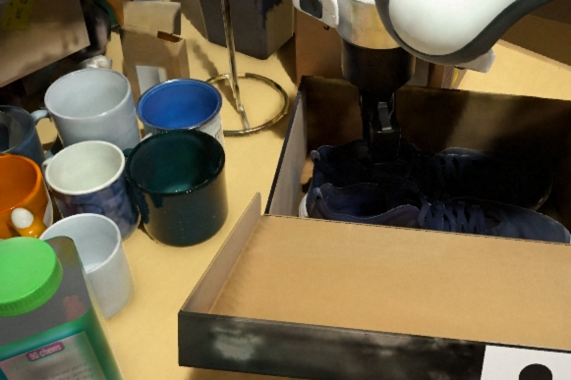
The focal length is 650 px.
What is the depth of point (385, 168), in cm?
71.6
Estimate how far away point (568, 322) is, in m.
0.475
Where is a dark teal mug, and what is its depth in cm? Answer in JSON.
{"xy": [164, 180], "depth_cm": 76.3}
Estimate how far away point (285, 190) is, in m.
0.695
